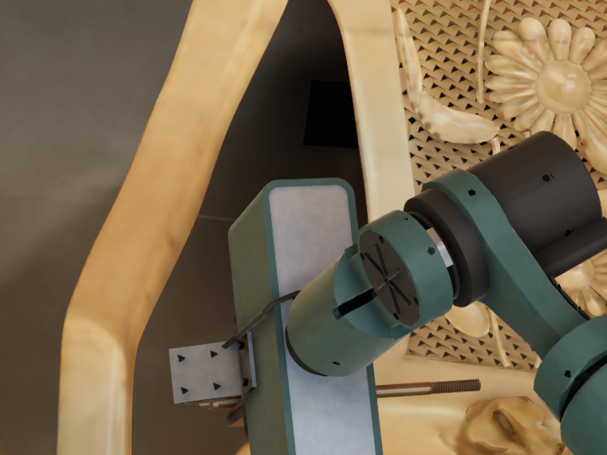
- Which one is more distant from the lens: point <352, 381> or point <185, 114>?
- Point <185, 114>, I'd say.
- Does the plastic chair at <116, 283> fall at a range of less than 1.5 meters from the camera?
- no
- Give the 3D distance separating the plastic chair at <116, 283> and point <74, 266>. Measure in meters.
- Somewhere around 1.28 meters.
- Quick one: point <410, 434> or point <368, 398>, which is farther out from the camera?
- I think point <410, 434>.
